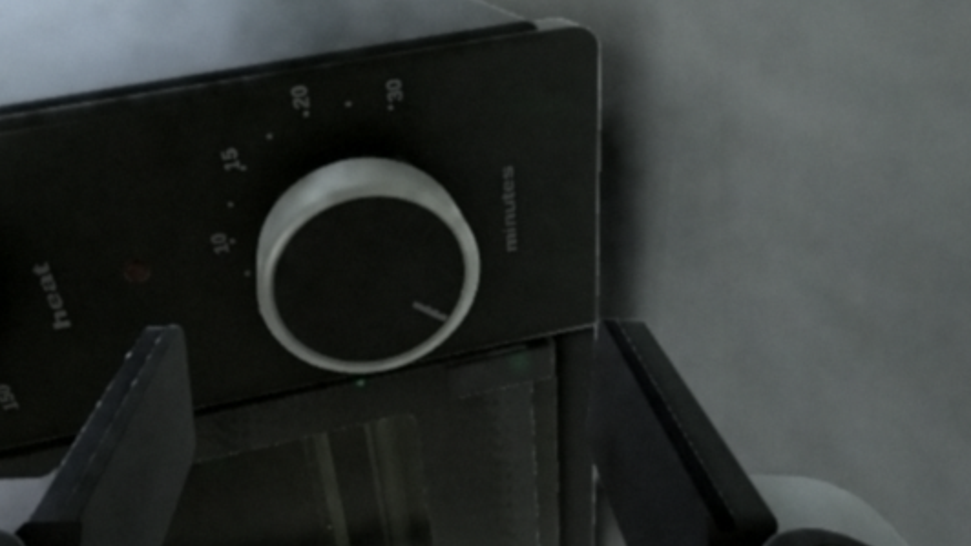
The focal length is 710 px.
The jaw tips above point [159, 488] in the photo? Yes.
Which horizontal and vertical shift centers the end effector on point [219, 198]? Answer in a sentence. The lateral and vertical move bringing the gripper in line with point [219, 198] is 1.3 inches to the left and 0.5 inches up.
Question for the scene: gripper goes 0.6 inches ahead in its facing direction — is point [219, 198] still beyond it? yes
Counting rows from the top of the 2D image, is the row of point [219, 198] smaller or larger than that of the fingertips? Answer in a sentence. The row number is smaller for point [219, 198].
